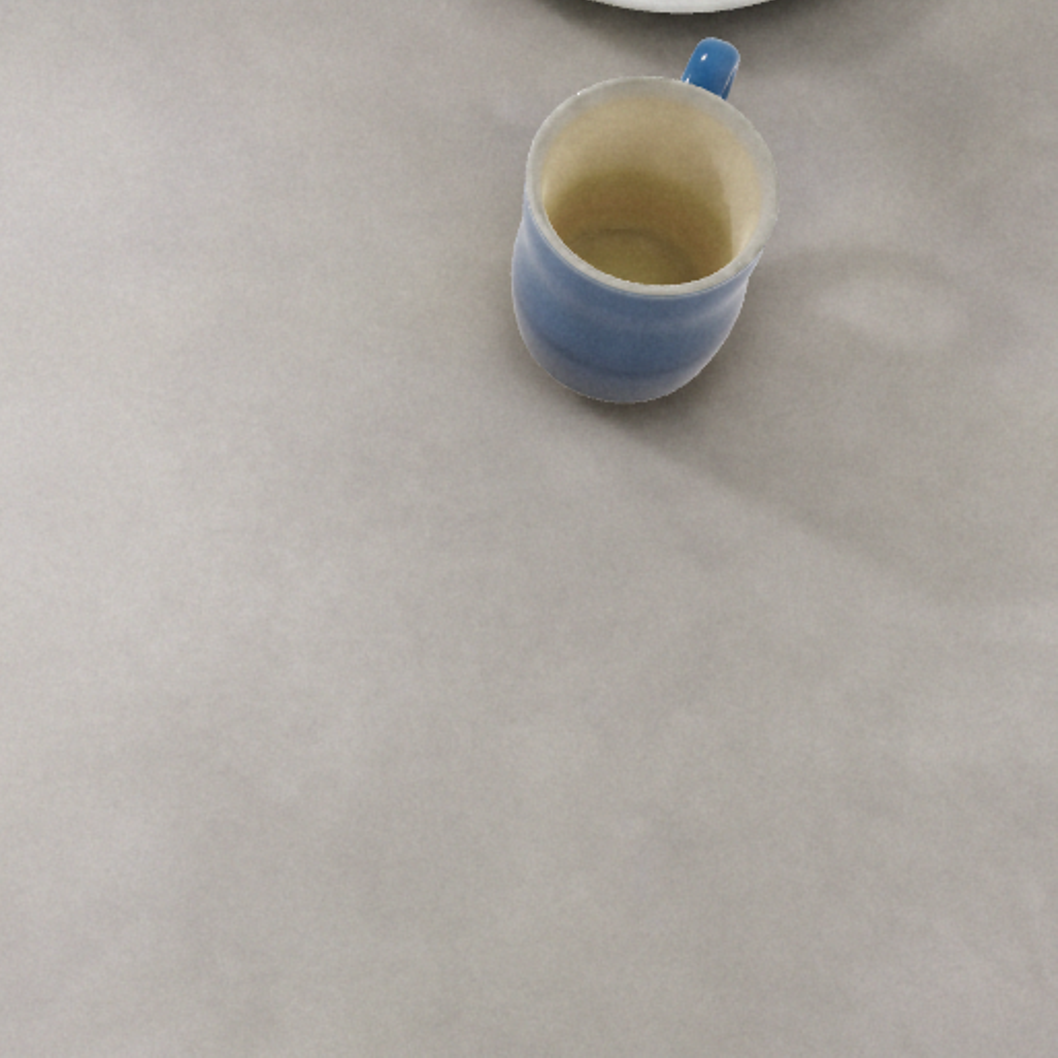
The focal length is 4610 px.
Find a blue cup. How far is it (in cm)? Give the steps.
Position in the image: (601, 229)
Edges: (594, 84), (690, 381)
Apparent size = sqrt((690 - 594)^2 + (381 - 84)^2) = 312 px
Real size ≈ 8.0 cm
Depth = focal length * real size / apparent size = 4610 * 8.0 / 312 = 118.2 cm
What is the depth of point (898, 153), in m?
1.221
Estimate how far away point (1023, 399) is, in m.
1.184
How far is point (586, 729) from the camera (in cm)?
113.4
